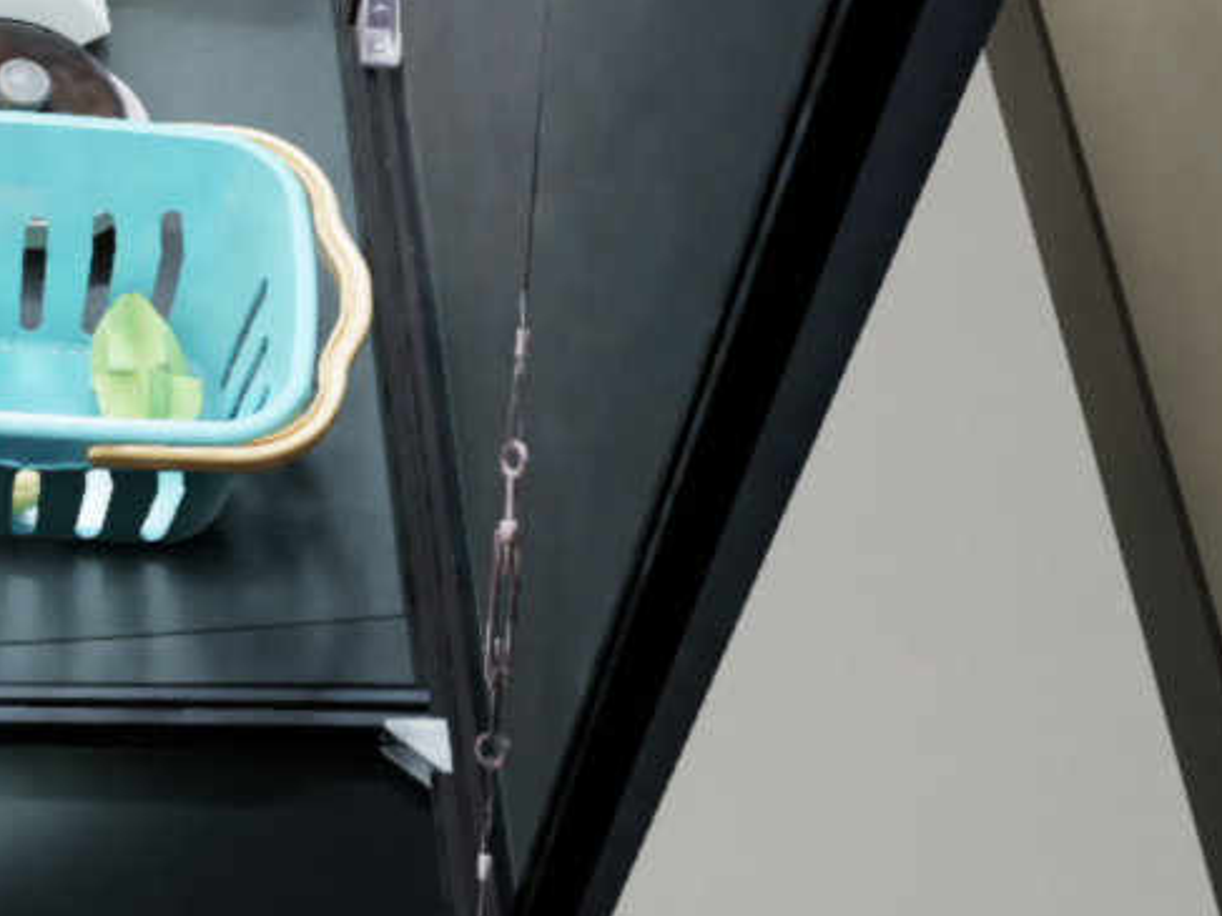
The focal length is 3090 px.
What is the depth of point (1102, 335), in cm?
253.5
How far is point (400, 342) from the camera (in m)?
1.51
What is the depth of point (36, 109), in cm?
150.6
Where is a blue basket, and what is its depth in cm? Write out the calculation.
Pixel: (242, 199)
Edges: (17, 534), (48, 113)
Apparent span = sqrt((48 - 17)^2 + (534 - 113)^2) = 422 px
Real span ≈ 19.2 cm
Distance from the camera = focal length * real span / apparent span = 3090 * 19.2 / 422 = 140.6 cm
